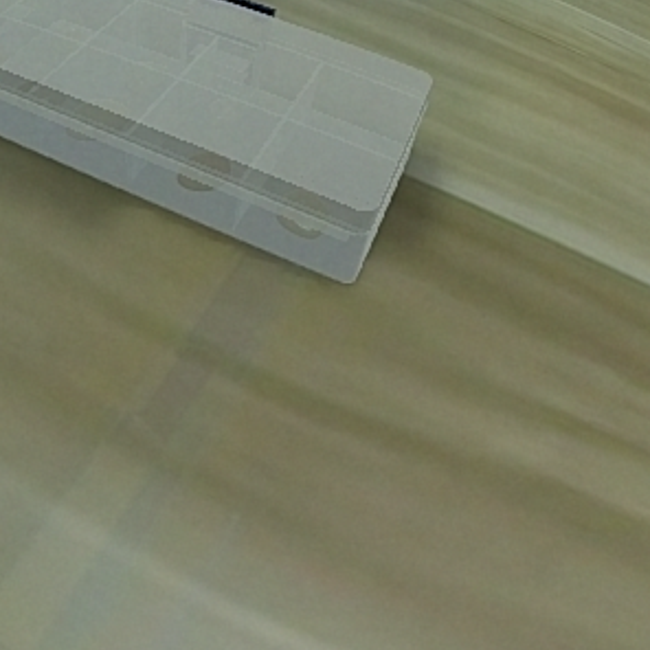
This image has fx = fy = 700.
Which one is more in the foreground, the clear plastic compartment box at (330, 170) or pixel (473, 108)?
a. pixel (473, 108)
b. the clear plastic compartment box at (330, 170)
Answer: b.
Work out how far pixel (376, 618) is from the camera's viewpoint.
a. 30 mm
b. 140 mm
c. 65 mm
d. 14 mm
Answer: b.
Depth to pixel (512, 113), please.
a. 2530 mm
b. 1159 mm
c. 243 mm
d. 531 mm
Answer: c.
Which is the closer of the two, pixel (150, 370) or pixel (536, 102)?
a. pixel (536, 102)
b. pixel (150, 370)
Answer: b.
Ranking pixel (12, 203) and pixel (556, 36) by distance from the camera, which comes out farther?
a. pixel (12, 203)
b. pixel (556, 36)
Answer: b.
